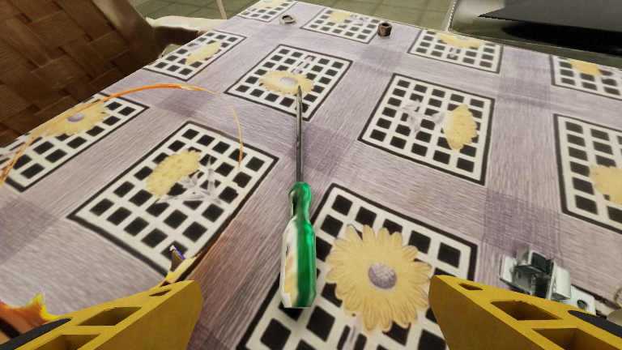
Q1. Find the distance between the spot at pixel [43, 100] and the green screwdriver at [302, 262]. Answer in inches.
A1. 19.8 inches

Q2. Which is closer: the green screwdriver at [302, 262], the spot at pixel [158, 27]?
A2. the green screwdriver at [302, 262]

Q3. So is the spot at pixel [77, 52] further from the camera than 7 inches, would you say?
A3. yes

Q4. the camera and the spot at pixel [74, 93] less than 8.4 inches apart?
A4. no

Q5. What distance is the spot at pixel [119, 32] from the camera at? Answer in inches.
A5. 15.6 inches

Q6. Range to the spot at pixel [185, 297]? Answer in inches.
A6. 3.2 inches

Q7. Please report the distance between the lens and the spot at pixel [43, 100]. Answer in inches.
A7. 13.5 inches

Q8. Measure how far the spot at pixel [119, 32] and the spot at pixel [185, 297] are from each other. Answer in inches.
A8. 21.2 inches

